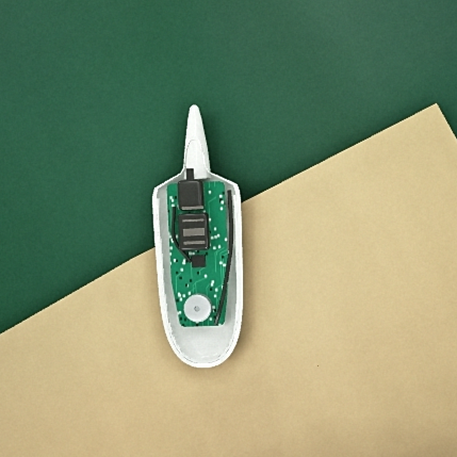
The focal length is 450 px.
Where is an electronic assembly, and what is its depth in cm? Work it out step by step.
Pixel: (207, 276)
Opposite edges: (191, 106), (205, 367)
Size in pixels = √((205 − 191)² + (367 − 106)²) = 261 px
Physical size ≈ 11.4 cm
Depth = focal length × physical size / size in pixels = 450 × 11.4 / 261 = 19.7 cm
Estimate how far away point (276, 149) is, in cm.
20.8
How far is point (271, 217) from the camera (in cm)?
20.2
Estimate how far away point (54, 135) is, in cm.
21.5
